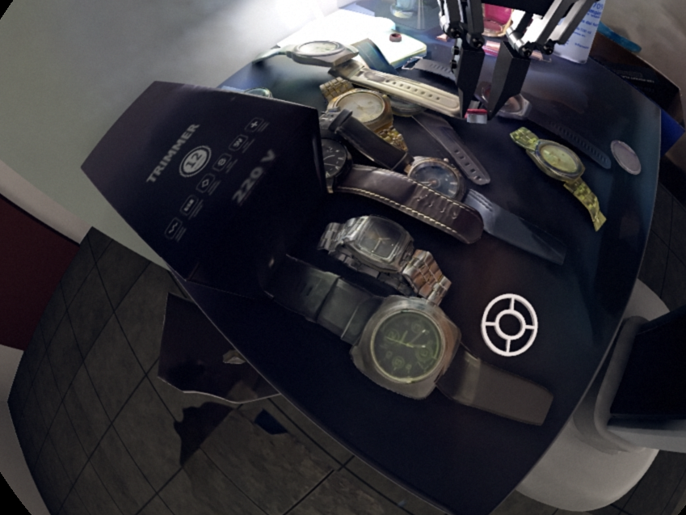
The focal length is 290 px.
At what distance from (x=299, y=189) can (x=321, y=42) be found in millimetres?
190

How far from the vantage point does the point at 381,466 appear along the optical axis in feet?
0.471

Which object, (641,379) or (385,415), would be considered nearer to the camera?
(385,415)

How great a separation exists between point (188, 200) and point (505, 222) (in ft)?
0.648

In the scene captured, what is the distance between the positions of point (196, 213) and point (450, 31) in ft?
0.499

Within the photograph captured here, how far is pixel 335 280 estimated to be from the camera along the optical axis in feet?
0.568

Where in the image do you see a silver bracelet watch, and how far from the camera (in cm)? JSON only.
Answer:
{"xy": [368, 234], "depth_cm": 17.9}

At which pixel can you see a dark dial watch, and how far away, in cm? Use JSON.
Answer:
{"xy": [418, 166], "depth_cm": 19.7}

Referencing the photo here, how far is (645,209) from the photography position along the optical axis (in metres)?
0.163

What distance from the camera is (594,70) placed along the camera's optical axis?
235mm

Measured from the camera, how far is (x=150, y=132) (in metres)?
0.159

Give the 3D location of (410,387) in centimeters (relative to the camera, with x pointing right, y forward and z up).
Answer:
(3.7, 14.6, -7.2)

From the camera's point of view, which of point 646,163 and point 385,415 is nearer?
point 385,415

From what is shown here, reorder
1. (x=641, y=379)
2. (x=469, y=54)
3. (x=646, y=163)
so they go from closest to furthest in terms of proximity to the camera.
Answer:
(x=469, y=54) < (x=646, y=163) < (x=641, y=379)

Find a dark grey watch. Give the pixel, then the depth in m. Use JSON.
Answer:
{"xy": [515, 107], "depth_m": 0.217}

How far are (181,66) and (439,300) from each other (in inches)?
14.21

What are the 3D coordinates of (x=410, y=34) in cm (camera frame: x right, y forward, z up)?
(8.4, 28.9, 28.8)

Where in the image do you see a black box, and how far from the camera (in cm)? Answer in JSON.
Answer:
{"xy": [254, 182], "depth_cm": 12.4}

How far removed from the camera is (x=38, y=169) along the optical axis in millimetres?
177

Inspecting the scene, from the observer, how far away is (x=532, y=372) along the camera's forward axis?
14.7cm

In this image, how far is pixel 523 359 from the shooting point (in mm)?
151
